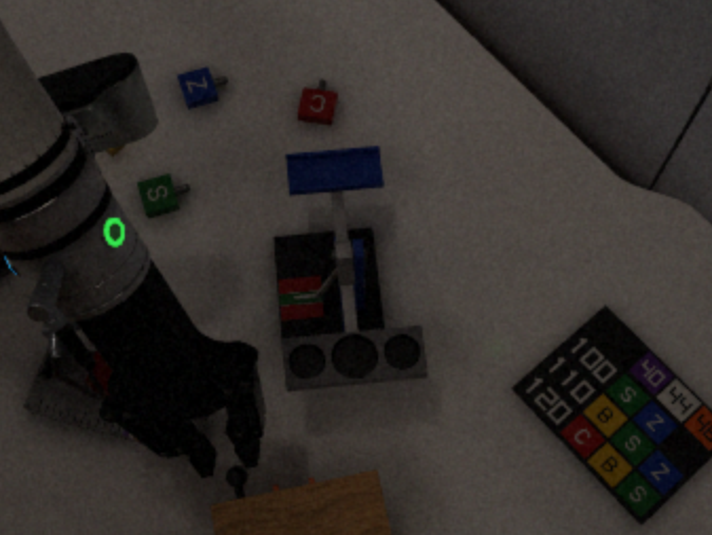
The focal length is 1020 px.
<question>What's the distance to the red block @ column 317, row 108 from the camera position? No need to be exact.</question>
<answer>30 inches.</answer>
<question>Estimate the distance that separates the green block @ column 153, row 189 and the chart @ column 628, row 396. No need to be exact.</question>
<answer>14 inches.</answer>
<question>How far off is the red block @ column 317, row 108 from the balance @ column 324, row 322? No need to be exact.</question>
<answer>7 inches.</answer>
